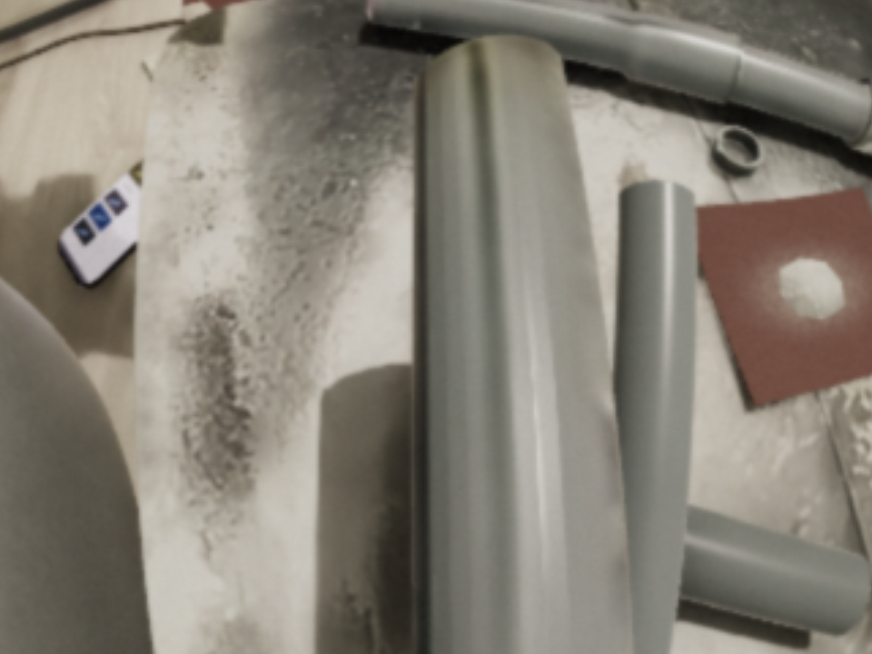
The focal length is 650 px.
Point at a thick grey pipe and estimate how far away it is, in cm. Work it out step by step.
Position in the image: (521, 358)
Edge pixels: (411, 437), (618, 435)
Span in the image = sqrt((618 - 411)^2 + (437 - 435)^2) = 207 px
Physical span: about 2.7 cm
Depth = focal length * physical span / span in the image = 650 * 2.7 / 207 = 8.5 cm
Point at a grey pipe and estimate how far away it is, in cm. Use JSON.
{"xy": [718, 565], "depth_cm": 15.4}
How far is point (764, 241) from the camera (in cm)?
22.7
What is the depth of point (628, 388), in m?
0.150
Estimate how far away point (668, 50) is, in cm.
23.5
